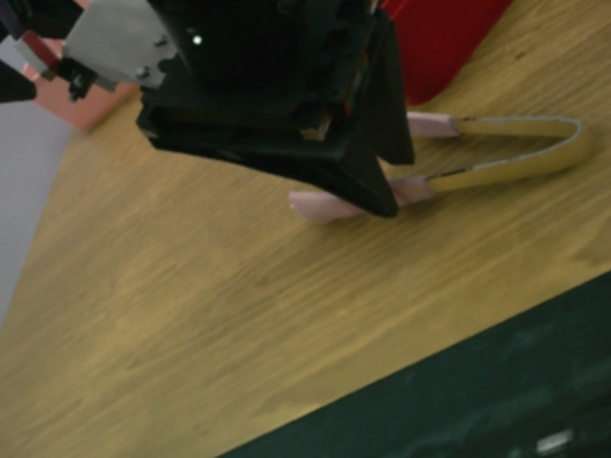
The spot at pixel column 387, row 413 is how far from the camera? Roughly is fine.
~0.38 metres

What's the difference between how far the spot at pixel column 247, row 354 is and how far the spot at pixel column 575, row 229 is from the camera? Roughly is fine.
~0.13 metres

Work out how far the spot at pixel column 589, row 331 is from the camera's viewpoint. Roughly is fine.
~0.33 metres

